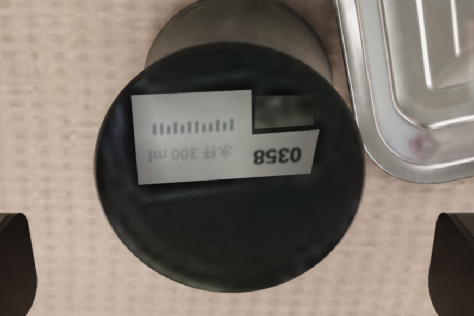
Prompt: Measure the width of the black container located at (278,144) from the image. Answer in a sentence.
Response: A grasp on the black container located at (278,144) requires a jaw opening of about 7.8 centimetres.

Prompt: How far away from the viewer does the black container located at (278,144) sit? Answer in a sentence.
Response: In camera coordinates, the black container located at (278,144) has a depth of 14.1 centimetres.

